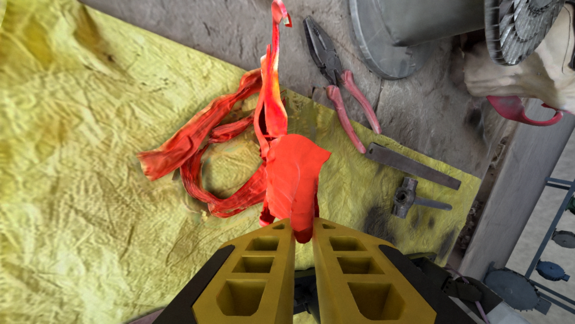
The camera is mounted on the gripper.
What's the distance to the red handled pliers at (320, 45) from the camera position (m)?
0.209

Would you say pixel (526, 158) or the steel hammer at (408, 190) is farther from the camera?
pixel (526, 158)

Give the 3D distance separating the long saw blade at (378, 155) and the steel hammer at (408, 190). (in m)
0.121

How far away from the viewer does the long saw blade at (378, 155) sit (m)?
0.315

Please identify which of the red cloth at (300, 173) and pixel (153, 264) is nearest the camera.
red cloth at (300, 173)

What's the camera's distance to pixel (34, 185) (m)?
0.118

